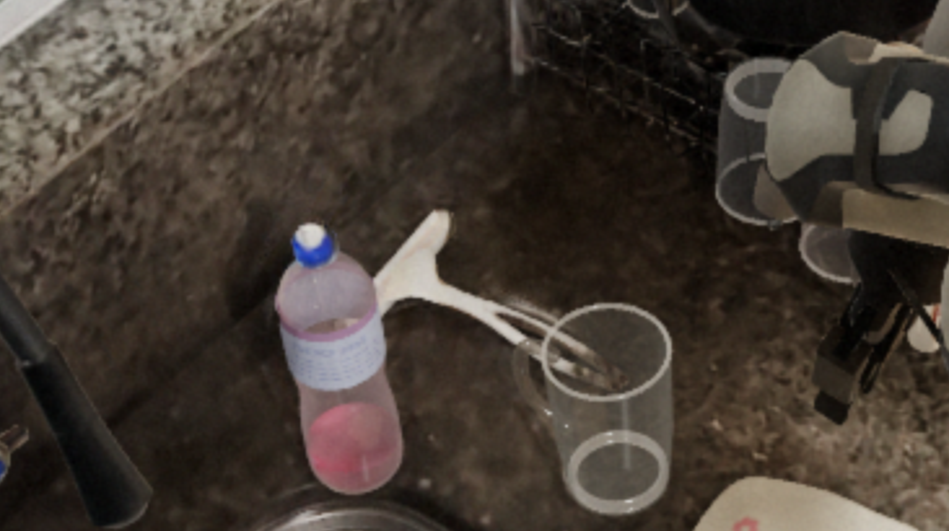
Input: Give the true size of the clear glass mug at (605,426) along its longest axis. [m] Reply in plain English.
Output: Around 0.14 m, longest side.
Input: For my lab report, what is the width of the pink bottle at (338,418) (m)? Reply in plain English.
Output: 0.06 m
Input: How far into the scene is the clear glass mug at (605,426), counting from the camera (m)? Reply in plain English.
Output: Roughly 1.81 m from the viewpoint.
